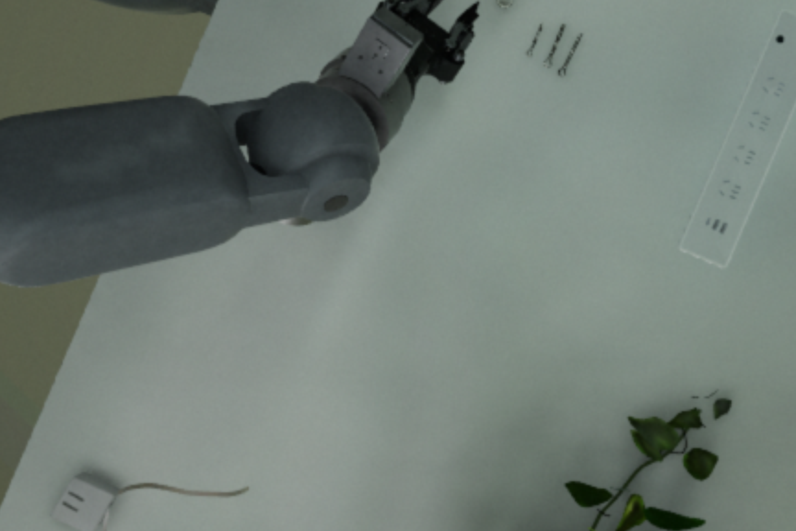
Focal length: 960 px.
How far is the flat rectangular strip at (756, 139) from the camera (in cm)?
108.7
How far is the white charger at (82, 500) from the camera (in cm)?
100.1
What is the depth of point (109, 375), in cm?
103.4
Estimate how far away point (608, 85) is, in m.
1.061
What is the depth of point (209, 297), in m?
1.039
